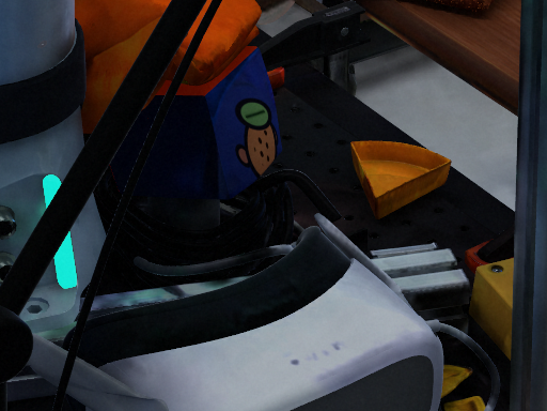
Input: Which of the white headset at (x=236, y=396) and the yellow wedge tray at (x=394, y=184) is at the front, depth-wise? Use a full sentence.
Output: Looking at the white headset at (x=236, y=396) and the yellow wedge tray at (x=394, y=184), the camera sits closer to the white headset.
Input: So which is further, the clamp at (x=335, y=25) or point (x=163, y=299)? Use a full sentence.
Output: Of the clamp at (x=335, y=25) and point (x=163, y=299), the one farther from the camera is the clamp at (x=335, y=25).
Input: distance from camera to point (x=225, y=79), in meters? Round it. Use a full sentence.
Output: The camera is separated from point (x=225, y=79) by 1.8 meters.
